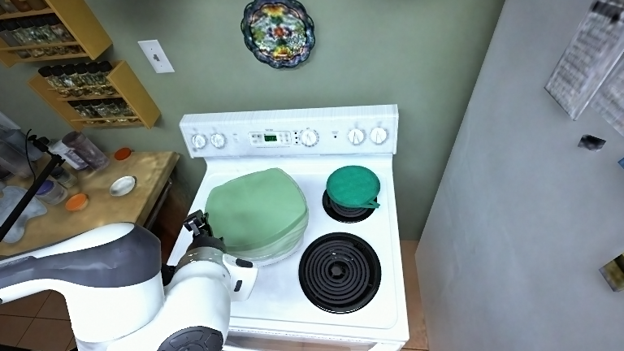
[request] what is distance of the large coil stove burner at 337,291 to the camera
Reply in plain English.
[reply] The depth is 79.5 cm.
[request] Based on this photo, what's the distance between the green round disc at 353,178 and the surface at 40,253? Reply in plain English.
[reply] Close to 85.1 cm.
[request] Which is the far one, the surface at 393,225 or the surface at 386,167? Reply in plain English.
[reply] I think the surface at 386,167.
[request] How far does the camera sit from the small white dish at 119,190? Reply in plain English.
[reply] The depth is 117.2 cm.
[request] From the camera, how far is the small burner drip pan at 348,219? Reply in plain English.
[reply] Close to 93.8 cm.
